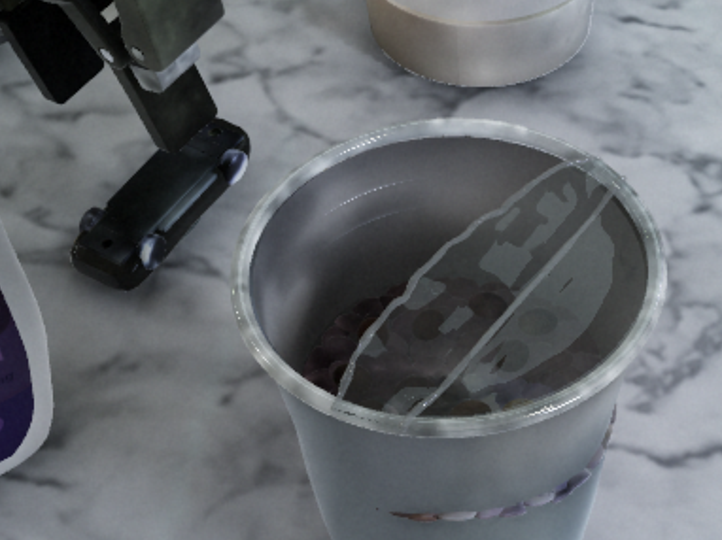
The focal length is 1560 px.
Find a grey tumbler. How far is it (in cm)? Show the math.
Pixel: (486, 382)
Endpoints: (300, 446), (667, 284)
Size in the image = sqrt((667 - 300)^2 + (446 - 284)^2) = 401 px
Physical size ≈ 9.1 cm
Depth = focal length * physical size / size in the image = 1560 * 9.1 / 401 = 35.4 cm
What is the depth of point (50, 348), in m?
0.494
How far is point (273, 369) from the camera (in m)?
0.328
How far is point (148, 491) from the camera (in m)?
0.457
